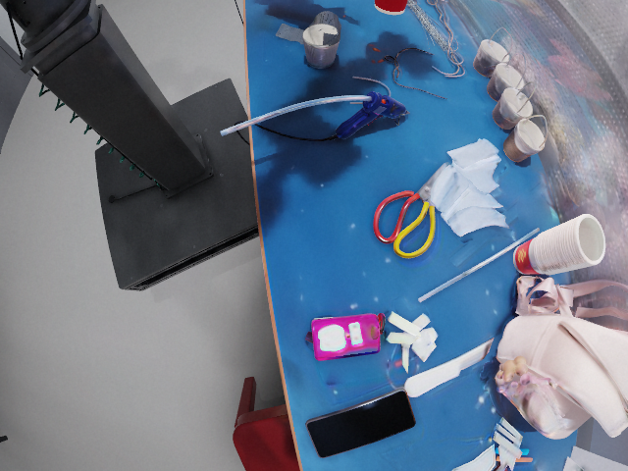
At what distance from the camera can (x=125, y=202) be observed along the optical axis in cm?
84.8

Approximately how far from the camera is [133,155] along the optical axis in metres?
0.61

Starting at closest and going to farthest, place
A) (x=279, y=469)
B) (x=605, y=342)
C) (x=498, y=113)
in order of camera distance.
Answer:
1. (x=605, y=342)
2. (x=498, y=113)
3. (x=279, y=469)

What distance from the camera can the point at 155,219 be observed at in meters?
0.83

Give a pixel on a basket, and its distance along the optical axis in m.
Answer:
[512, 105], 0.490 m

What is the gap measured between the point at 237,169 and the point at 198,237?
0.24 meters

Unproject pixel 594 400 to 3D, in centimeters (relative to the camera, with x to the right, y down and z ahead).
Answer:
(33.6, 19.8, 19.7)

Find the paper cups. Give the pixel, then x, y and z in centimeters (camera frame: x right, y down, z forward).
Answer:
[526, 263], at (35.9, 4.7, 40.8)

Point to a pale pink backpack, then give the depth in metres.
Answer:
(547,360), 0.288 metres

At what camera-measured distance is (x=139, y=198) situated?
85.0 cm

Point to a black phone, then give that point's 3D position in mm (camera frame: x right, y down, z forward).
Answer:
(332, 431), at (28, 303, 387)

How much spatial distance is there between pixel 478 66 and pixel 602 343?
1.985 feet

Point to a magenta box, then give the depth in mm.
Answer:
(360, 330), 399 mm

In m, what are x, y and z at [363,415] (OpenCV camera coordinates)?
(0.076, 0.277, 0.392)

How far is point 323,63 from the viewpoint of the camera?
1.692 ft

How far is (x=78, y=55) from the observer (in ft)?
0.99

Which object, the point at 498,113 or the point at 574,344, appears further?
the point at 498,113

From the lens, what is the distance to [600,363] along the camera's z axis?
0.21 meters

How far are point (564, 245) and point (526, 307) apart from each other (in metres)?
0.15

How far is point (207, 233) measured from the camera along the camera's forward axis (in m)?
0.82

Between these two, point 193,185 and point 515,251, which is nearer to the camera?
point 515,251

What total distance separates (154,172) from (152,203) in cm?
17.2
